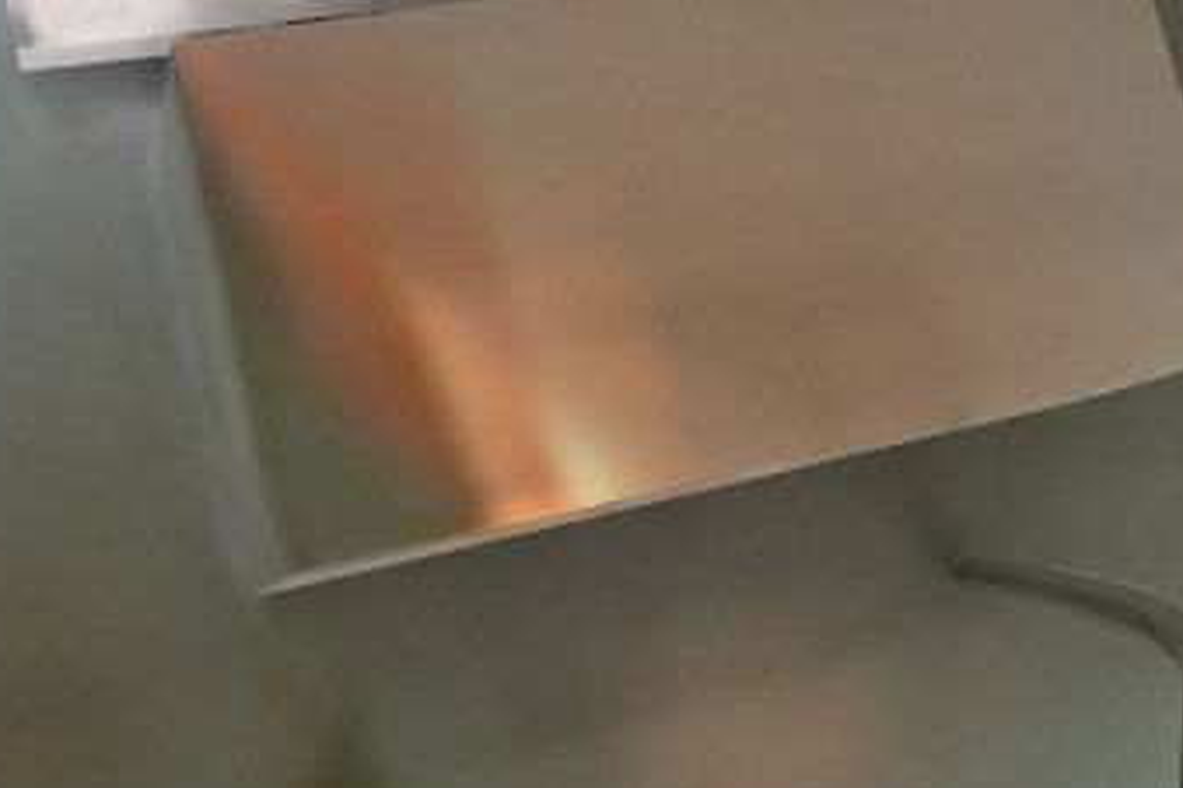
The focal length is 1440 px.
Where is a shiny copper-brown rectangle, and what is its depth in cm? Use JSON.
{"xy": [537, 292], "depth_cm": 20.2}
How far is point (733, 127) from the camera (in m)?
0.212
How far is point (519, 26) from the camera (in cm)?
20.8
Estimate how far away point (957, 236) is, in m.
0.217
